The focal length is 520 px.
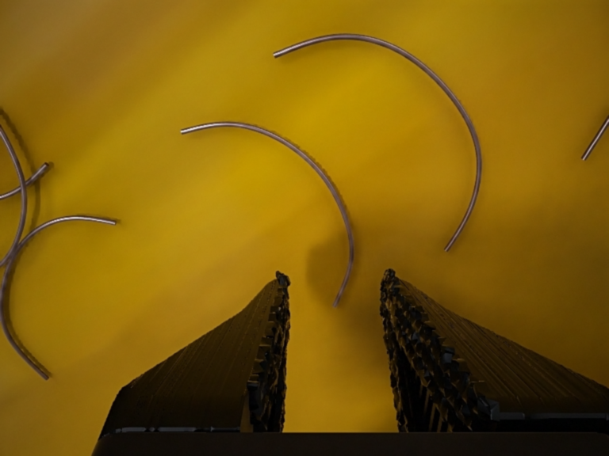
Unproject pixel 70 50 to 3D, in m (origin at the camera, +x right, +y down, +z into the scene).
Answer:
(-0.062, -0.047, 0.137)

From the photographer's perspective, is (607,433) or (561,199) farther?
(561,199)

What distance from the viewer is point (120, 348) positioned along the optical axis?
187 millimetres

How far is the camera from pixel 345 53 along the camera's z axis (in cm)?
13.7

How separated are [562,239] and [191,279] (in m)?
0.12

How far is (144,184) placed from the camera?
155 mm

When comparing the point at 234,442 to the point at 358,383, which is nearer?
the point at 234,442

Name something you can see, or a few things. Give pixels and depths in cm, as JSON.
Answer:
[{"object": "thin curved wire", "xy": [36, 370], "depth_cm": 18.8}]

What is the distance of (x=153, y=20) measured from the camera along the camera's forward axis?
13.3cm

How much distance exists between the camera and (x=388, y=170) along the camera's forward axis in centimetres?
15.3

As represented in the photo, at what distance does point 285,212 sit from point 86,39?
72 millimetres

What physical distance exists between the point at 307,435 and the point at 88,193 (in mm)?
116

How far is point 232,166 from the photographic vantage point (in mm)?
153

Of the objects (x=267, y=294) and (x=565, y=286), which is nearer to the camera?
(x=267, y=294)

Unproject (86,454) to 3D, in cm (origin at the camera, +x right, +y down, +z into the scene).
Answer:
(-9.0, 9.4, 21.5)

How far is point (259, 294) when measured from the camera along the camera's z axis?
12.7cm

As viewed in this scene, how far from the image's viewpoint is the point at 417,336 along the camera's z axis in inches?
4.36

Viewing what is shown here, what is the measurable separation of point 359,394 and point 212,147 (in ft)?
0.36
